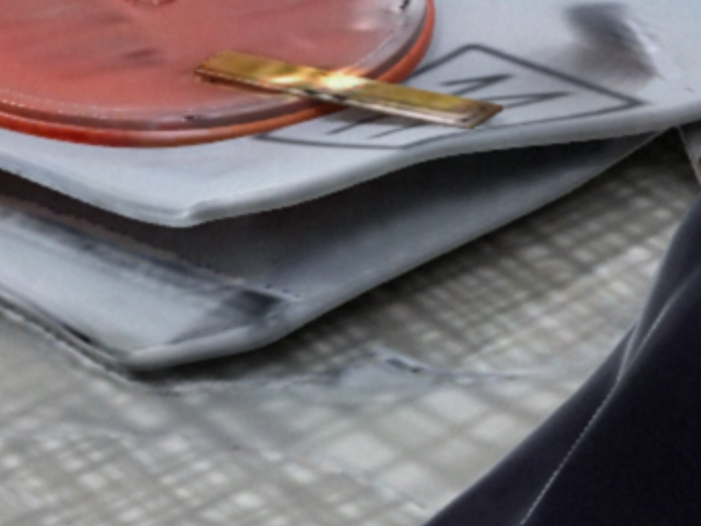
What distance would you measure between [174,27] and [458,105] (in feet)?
0.131

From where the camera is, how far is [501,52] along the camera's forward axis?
1.459ft

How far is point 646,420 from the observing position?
21.8 centimetres

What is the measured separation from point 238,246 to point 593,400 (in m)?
0.183

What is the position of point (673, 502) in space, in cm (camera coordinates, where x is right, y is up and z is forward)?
(1.7, -1.3, 21.3)

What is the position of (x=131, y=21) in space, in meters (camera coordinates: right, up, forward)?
(-0.025, 0.027, 0.447)

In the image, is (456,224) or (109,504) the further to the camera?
(456,224)

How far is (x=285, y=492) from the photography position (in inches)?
15.32

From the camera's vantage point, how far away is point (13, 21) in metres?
0.447

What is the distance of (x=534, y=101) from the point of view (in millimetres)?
433

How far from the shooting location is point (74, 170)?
0.419 metres

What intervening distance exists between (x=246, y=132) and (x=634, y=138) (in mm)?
46

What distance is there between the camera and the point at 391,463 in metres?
0.392

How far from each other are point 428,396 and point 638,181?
0.164 ft

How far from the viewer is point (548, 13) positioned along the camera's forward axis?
0.452 meters

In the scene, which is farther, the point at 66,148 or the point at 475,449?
the point at 66,148

